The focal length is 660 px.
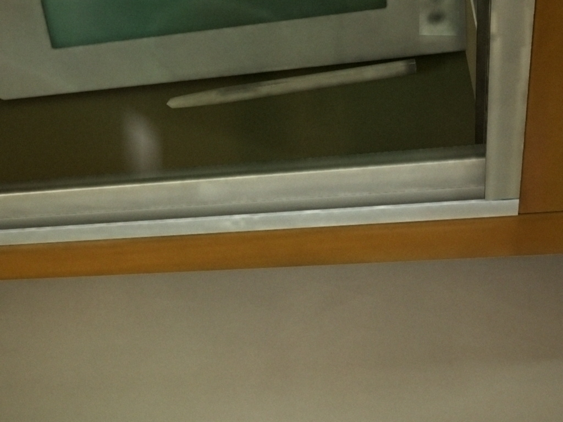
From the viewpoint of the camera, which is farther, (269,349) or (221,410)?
(269,349)

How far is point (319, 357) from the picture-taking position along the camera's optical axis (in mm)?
361

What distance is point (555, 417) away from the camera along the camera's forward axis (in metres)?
0.31

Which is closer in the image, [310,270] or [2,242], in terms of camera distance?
[2,242]

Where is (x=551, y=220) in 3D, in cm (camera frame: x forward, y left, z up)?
(27.8, -11.5, -0.4)

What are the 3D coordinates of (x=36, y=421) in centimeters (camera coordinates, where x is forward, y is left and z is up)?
(36.3, 13.6, -11.7)

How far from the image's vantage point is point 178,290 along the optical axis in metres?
0.42

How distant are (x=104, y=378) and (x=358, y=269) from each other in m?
0.16

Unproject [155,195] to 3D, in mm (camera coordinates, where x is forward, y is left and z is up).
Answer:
(300, 58, 7)

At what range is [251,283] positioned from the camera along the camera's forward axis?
41.1 centimetres

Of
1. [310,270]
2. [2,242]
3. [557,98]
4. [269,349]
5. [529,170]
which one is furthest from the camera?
[310,270]

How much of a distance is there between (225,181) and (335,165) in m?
0.05

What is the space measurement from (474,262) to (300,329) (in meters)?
0.11

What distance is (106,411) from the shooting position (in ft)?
1.18

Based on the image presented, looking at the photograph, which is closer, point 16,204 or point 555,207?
point 555,207

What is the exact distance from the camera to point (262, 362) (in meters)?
0.37

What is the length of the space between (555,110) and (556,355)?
0.497 feet

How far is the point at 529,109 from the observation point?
24.3cm

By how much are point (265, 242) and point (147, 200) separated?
5.8 centimetres

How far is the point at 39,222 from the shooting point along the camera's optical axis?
323 mm

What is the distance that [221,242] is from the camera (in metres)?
0.31

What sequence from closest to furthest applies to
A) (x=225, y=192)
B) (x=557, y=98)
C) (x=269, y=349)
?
(x=557, y=98), (x=225, y=192), (x=269, y=349)

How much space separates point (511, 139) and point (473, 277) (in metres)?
0.15
